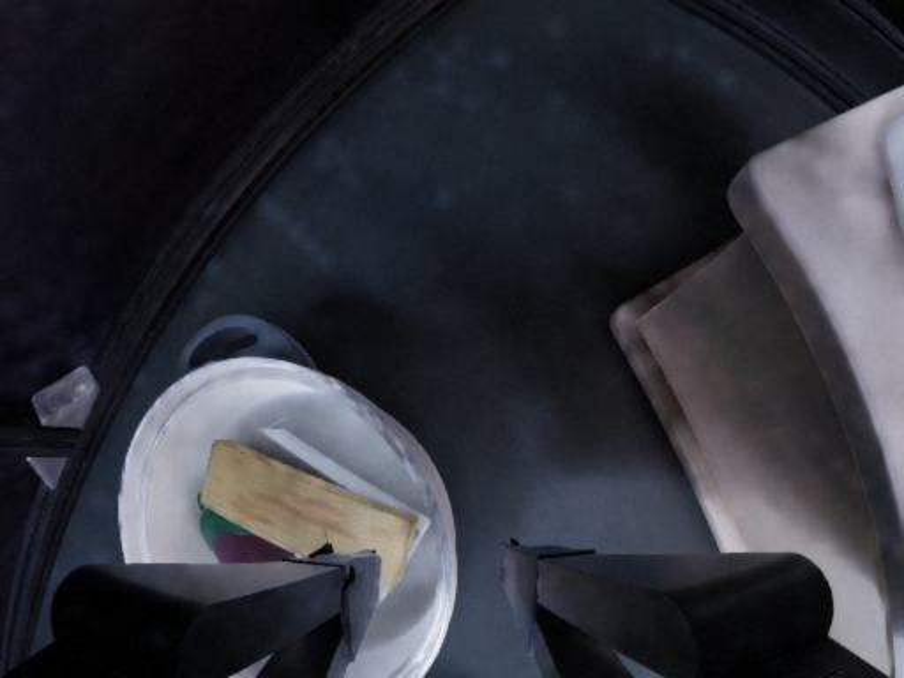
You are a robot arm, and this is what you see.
Hey, is the hand aimed at the spot at <489, 366> to within about 38 millimeters? Yes or no?
Answer:
No
Hey, is the hand aimed at the spot at <708, 371> to within about 40 millimeters? Yes or no?
Answer:
No
For alignment with the spot at <57, 175>, what lateral step should the arm take? (Unit: millimetres)
Answer:
Left: 151 millimeters
